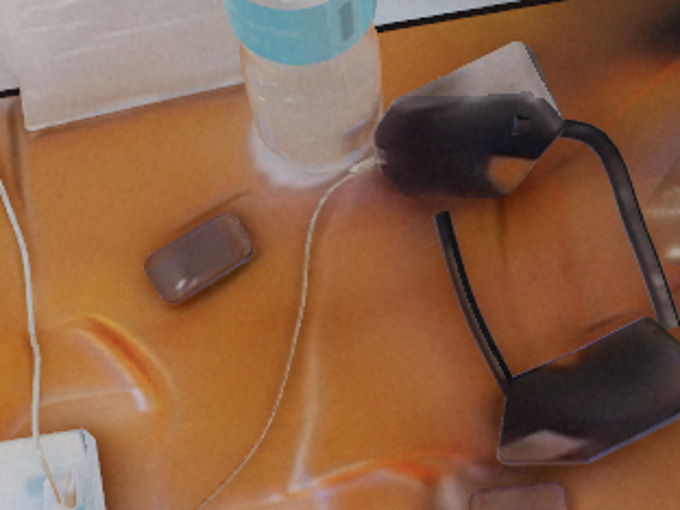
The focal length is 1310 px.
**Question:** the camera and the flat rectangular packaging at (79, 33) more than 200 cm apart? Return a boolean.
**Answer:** false

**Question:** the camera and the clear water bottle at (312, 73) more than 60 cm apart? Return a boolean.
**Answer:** true

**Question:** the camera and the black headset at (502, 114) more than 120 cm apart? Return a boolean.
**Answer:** false

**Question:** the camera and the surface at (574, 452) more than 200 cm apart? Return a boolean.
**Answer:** false

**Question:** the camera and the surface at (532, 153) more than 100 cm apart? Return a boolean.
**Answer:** false

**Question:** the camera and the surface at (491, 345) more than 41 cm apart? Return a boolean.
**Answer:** true

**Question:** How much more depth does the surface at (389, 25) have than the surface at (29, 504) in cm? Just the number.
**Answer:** 14

